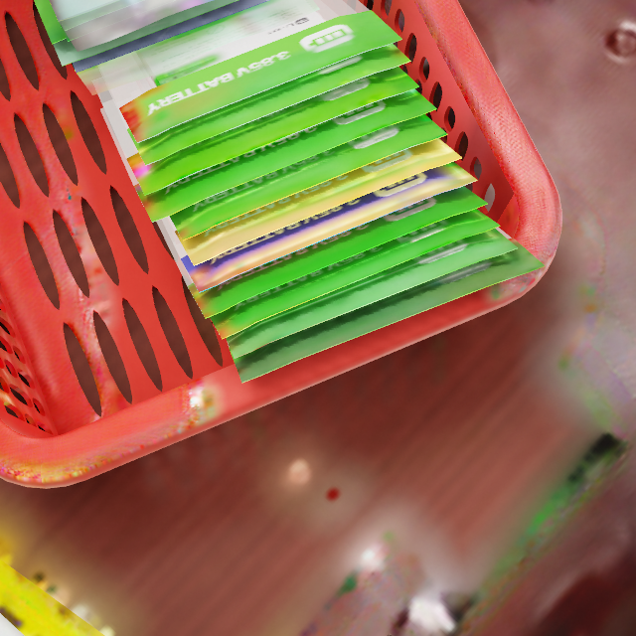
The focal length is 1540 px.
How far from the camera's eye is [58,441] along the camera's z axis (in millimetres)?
459

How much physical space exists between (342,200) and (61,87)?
15.4 cm

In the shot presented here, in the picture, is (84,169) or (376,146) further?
(84,169)

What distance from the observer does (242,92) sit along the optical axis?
0.49m

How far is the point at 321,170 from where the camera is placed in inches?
18.84

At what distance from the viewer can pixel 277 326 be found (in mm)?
450

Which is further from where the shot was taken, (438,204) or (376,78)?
(376,78)

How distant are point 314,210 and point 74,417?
12.1cm

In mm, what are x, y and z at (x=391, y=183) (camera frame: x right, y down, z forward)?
(22, -41, 470)

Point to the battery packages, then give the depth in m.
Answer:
(140, 59), 0.531 m

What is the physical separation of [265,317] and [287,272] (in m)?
0.02

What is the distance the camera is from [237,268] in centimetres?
46.1

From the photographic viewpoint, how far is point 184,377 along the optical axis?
53.1 cm

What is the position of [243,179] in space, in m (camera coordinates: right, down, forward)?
(-0.023, -0.043, 0.478)

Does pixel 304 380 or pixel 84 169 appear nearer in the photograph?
pixel 304 380

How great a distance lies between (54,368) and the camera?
0.53 m

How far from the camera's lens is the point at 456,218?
0.47 m

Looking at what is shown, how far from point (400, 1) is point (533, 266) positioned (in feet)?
0.40
